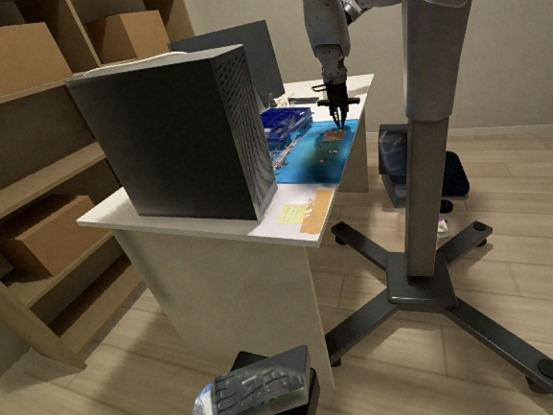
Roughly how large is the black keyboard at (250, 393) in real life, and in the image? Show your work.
Real size ≈ 20.2 cm
Edge pixels: (214, 407), (309, 372)
Size in the image = sqrt((309 - 214)^2 + (407 - 372)^2) = 101 px
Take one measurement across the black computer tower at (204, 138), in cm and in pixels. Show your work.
Real size ≈ 38.2 cm
Edge pixels: (109, 162), (263, 125)
Size in the image = sqrt((263 - 109)^2 + (162 - 125)^2) = 158 px
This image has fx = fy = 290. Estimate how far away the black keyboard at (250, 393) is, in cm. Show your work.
Distance = focal length * real size / size in the image = 290 * 20.2 / 101 = 58.0 cm
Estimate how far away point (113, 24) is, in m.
1.520
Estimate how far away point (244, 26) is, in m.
1.275
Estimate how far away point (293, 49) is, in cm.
261.9
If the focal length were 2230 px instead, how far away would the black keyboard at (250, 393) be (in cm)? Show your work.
Distance = focal length * real size / size in the image = 2230 * 20.2 / 101 = 446.0 cm
